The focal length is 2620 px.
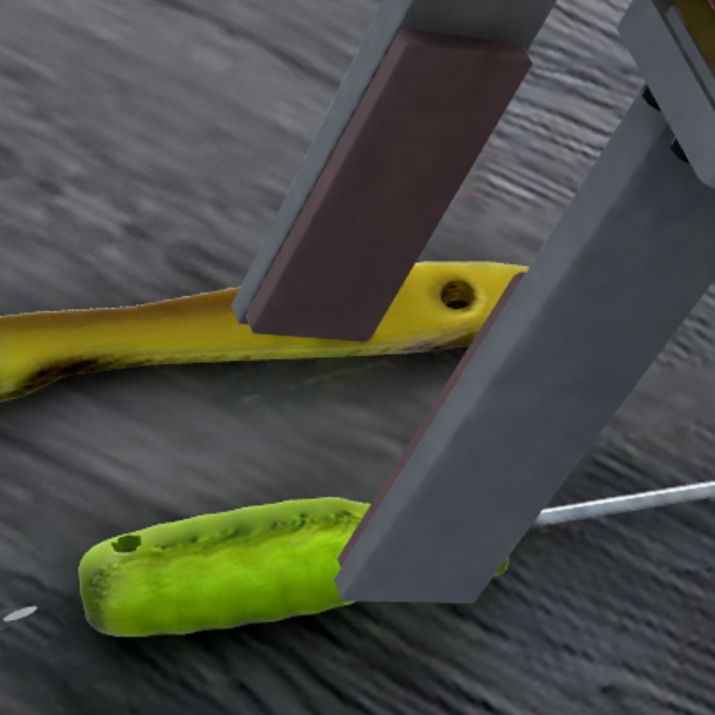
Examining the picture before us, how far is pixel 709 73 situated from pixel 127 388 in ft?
0.848

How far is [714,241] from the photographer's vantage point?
30.0 cm

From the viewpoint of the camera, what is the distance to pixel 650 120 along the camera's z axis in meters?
0.285

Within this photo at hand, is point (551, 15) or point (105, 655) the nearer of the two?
point (105, 655)

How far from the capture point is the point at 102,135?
53.6 cm

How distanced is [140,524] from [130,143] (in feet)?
0.284

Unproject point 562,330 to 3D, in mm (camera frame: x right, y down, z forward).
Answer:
(24, -3, 305)

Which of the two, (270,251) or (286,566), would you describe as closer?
(270,251)

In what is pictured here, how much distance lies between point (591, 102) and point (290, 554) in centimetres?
12.7

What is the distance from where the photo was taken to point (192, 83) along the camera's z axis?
1.777 feet

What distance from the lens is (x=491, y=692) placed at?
1.548 feet

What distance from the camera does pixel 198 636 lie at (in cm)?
48.0

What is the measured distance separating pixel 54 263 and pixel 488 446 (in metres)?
0.218

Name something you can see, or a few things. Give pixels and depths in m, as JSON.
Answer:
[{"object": "small green screwdriver", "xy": [265, 571], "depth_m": 0.464}]

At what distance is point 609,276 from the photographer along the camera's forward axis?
30.0 centimetres

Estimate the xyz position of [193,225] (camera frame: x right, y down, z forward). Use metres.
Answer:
(-0.033, -0.026, 0.524)

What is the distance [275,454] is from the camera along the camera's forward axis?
498 millimetres

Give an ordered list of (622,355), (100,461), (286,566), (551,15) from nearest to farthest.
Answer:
(622,355) < (286,566) < (100,461) < (551,15)
